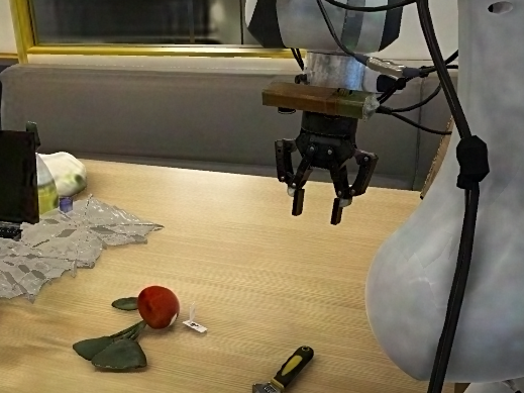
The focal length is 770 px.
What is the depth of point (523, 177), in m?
0.449
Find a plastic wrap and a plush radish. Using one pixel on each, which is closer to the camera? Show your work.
Plastic wrap: pixel (94, 219), depth ≈ 166.2 cm
Plush radish: pixel (102, 352), depth ≈ 124.6 cm
Comparison: 124.6 < 166.2
Closer: plush radish
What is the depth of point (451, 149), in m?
0.498
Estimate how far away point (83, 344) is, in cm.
127.9
